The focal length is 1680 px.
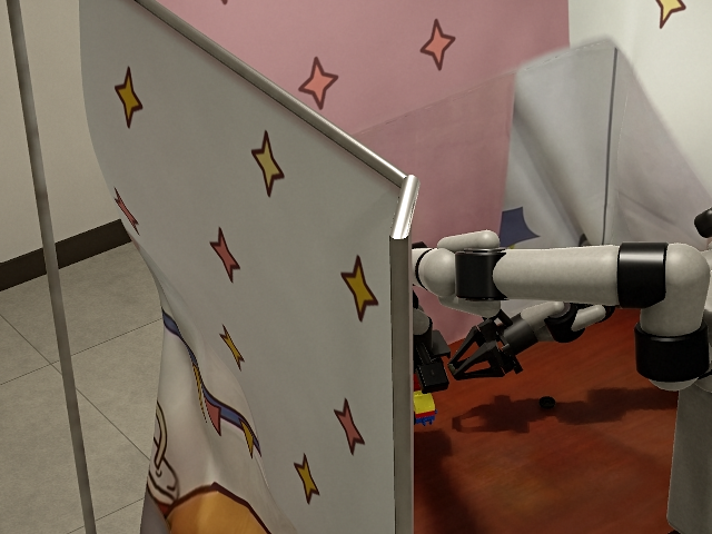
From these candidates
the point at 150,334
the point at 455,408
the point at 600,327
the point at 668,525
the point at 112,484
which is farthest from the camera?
the point at 150,334

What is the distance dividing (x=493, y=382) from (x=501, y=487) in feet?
0.926

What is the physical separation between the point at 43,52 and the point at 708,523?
8.223 ft

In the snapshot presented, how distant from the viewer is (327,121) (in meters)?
1.776

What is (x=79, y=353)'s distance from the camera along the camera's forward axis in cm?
429.8

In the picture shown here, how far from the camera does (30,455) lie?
3951 mm

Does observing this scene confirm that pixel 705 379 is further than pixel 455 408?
No

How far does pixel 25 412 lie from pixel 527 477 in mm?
1774

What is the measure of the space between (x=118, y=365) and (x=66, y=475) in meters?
0.437

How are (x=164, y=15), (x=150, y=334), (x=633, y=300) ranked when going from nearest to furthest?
1. (x=164, y=15)
2. (x=633, y=300)
3. (x=150, y=334)

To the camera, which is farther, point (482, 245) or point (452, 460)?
point (452, 460)

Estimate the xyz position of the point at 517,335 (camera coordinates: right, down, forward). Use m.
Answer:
(0.261, 0.110, 2.710)

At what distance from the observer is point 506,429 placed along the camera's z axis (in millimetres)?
2793

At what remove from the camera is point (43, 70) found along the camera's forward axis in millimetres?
4352

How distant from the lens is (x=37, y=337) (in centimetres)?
436.2

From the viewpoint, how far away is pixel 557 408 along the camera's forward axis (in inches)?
111.71

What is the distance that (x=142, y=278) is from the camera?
15.053 feet

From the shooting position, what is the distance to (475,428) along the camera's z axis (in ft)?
9.178

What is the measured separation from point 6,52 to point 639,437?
2.180 meters

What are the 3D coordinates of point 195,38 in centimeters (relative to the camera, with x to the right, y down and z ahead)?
(-18.9, -26.8, 197.1)

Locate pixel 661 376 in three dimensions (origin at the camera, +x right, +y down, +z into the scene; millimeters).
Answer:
(398, 143, 2187)

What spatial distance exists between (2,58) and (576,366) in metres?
1.974
